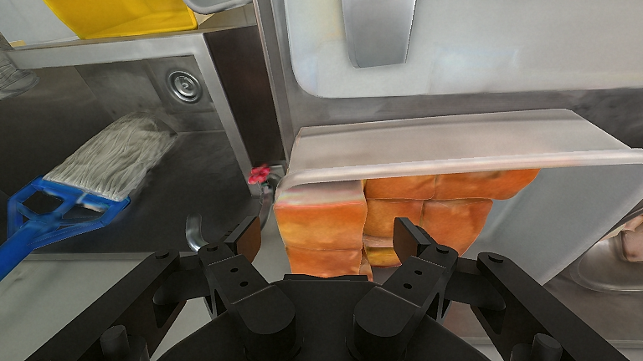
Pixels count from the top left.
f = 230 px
**Question:** Which one, up or down in the camera frame, makes the tool point straight at the spot at (527, 149)? Reply in plain English.
**Answer:** I'd say up.

**Question:** Test item: indicate whether the sink faucet at (270, 187) is located left or right of the gripper. Reply in plain English.
**Answer:** Left, that's it.

**Question:** sideways + vertical offset from gripper axis to the orange pork block at (342, 202)
I need it in cm. Reply in plain English.
**Answer:** Just 1.3cm to the right and 0.3cm up.

**Question:** To center the gripper on the spot at (282, 221), go left or right? Reply in plain English.
**Answer:** I'd say left.

**Question:** Is the tool tip left of the spot at (292, 215)? (Y/N)
**Answer:** N

